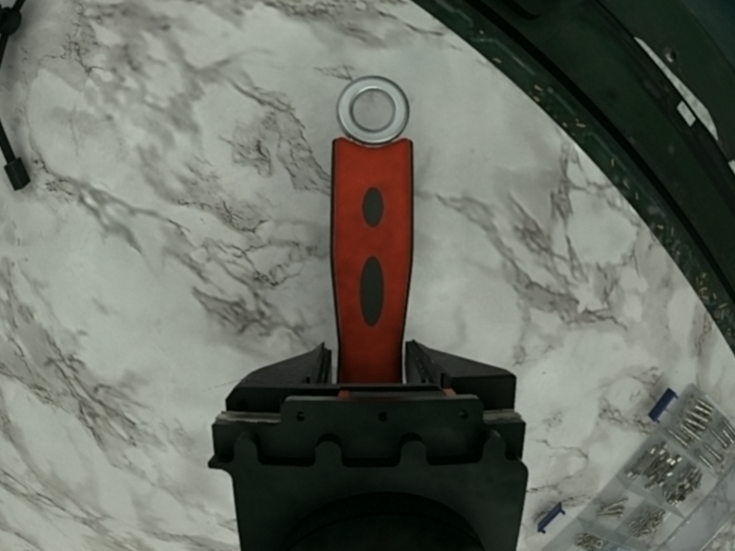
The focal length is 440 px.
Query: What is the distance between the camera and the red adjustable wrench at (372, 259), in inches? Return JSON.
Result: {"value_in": 6.8}
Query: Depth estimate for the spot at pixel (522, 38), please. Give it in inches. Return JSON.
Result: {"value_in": 8.8}
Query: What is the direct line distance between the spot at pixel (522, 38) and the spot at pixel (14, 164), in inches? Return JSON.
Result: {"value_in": 12.5}
